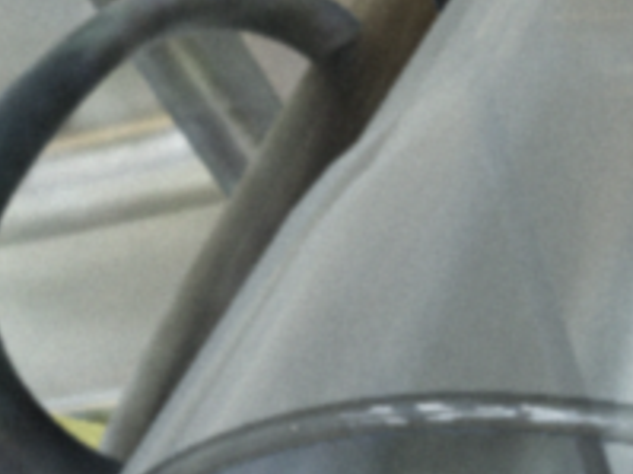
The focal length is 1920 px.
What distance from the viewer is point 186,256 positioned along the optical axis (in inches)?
26.47

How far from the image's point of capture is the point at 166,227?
0.69 m

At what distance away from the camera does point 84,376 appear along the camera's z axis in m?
0.65

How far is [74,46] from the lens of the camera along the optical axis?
373mm

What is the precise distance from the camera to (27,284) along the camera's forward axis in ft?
2.33
